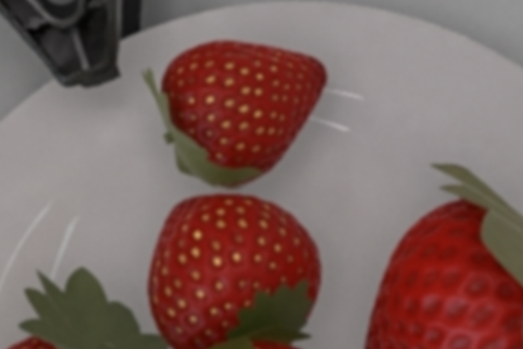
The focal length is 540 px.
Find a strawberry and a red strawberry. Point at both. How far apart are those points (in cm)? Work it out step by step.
Strawberry: at (224, 283), depth ≈ 8.6 cm
Red strawberry: at (450, 341), depth ≈ 7.6 cm
Difference across the image ≈ 3.3 cm
Depth difference = 8.6 - 7.6 = 1.0 cm
Distance = √(difference across the image² + depth difference²) = √(3.3² + 1.0²) = 3.4 cm
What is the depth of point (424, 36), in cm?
12.8
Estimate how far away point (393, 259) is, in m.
0.09
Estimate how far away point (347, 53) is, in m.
0.13
